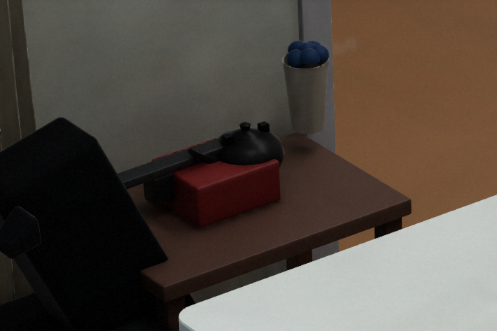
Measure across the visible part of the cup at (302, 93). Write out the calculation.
Real size ≈ 5.7 cm
Edges: (287, 93), (326, 95)
Size in pixels = √((326 - 287)² + (95 - 93)²) = 39 px
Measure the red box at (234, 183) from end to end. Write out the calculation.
Real size ≈ 16.7 cm
Edges: (167, 207), (279, 168)
Size in pixels = √((279 - 167)² + (207 - 168)²) = 119 px
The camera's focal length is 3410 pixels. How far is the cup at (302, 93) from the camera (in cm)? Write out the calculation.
Depth = focal length × real size / size in pixels = 3410 × 5.7 / 39 = 498.4 cm
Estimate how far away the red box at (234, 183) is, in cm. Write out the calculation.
Depth = focal length × real size / size in pixels = 3410 × 16.7 / 119 = 478.5 cm
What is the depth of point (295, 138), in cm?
501.7
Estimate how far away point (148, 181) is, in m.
4.760
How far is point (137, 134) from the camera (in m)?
4.881
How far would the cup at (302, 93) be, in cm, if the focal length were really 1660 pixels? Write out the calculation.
Depth = focal length × real size / size in pixels = 1660 × 5.7 / 39 = 242.6 cm
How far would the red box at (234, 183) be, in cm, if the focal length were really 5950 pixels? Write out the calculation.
Depth = focal length × real size / size in pixels = 5950 × 16.7 / 119 = 835.0 cm
